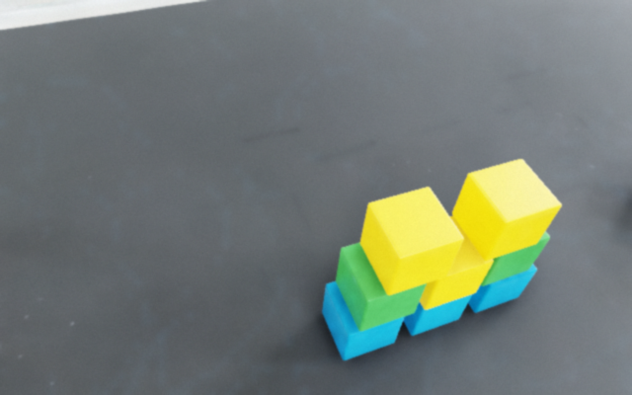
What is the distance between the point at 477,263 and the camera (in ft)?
0.798

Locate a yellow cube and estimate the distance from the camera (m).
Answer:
(407, 252), 0.208 m

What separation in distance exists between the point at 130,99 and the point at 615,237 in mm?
344

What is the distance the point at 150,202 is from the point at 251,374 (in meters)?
0.129

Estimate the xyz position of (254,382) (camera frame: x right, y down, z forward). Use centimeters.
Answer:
(-3.0, 9.1, 26.2)

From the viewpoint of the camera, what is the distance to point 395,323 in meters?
0.259

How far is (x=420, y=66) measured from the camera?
438 mm

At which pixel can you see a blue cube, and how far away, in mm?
[350,343], 256 mm

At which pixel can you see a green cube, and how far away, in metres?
(357, 277), 0.235 metres

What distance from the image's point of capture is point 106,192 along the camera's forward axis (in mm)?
334

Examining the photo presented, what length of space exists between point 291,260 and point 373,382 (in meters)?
0.083

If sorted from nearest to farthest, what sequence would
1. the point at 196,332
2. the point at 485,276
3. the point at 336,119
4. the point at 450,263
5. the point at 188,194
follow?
1. the point at 450,263
2. the point at 485,276
3. the point at 196,332
4. the point at 188,194
5. the point at 336,119

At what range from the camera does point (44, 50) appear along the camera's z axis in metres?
0.423

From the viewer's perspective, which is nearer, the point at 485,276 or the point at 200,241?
the point at 485,276

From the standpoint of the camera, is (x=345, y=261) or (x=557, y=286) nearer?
(x=345, y=261)

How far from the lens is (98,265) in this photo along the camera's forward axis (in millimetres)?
300

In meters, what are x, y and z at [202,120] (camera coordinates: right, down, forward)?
(-0.081, -0.055, 0.381)

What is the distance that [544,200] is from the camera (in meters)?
0.230

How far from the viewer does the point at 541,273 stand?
1.030 ft

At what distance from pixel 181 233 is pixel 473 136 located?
0.217 m
